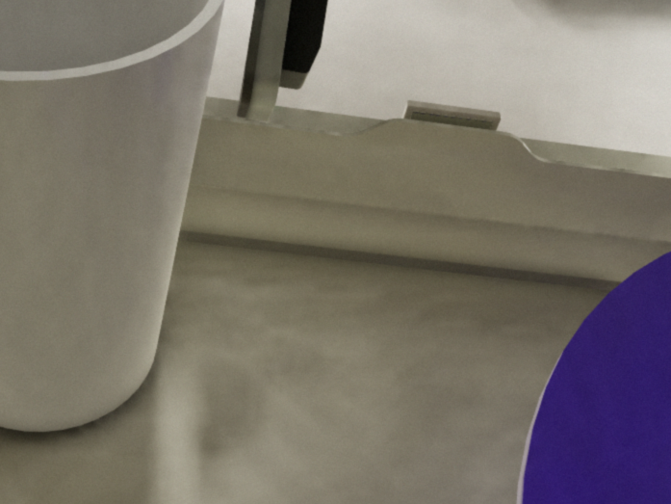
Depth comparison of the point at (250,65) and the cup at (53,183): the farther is the point at (250,65).
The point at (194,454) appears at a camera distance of 20.2 cm.
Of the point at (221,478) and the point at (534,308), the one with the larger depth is the point at (534,308).
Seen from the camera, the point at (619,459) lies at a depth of 18.5 cm.
